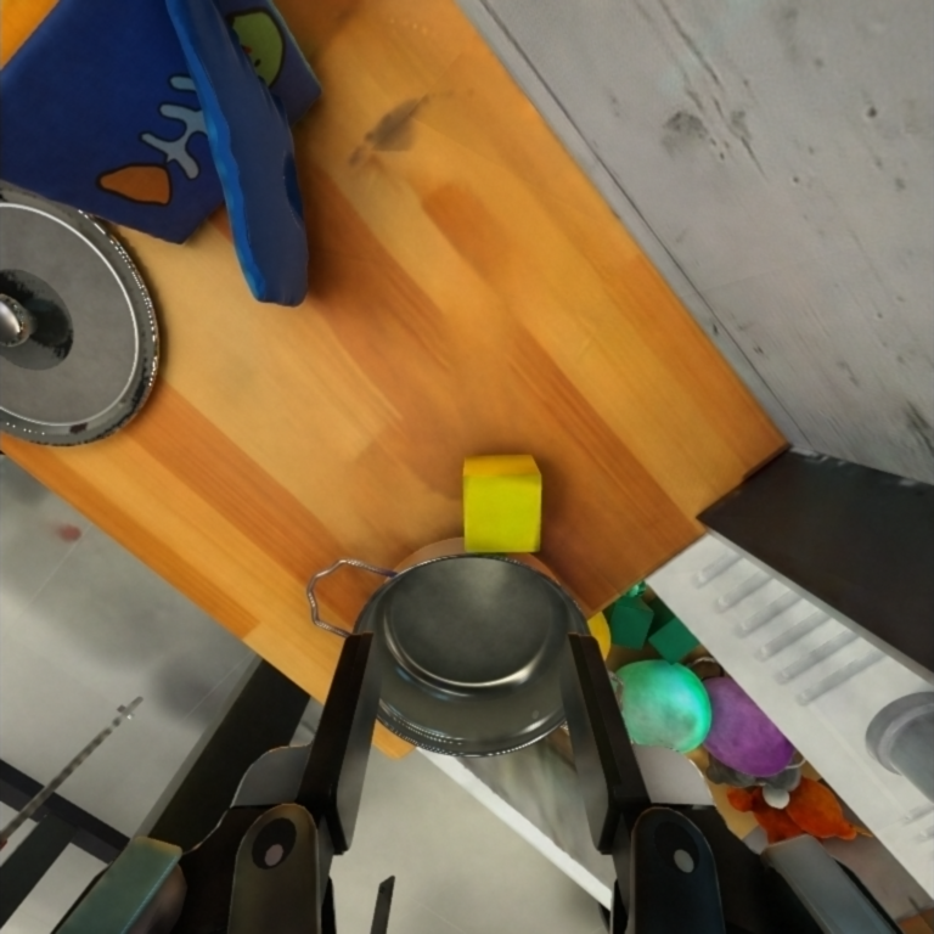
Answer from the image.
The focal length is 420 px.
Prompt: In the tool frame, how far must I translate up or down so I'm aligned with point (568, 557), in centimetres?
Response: 2.5 down

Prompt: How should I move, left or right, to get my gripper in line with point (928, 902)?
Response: right

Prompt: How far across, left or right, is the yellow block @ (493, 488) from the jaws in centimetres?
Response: 0.8 right

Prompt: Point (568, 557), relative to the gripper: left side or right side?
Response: right

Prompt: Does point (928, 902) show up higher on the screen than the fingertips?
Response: no

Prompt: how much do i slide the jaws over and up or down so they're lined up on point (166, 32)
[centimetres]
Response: 6.8 left / 14.2 up

